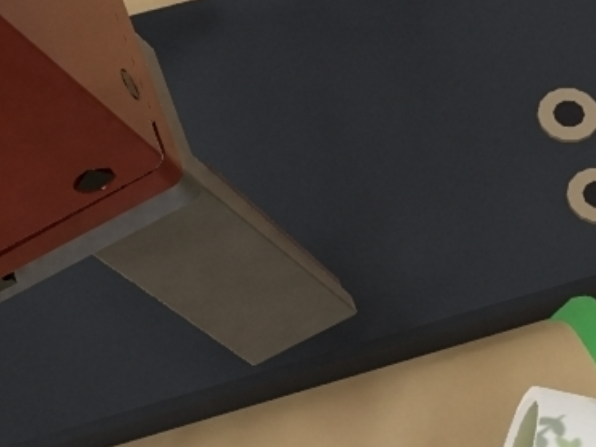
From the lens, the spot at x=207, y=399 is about 47.8 cm away.
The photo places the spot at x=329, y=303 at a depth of 43.1 cm.
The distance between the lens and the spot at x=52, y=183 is 32.0 cm.
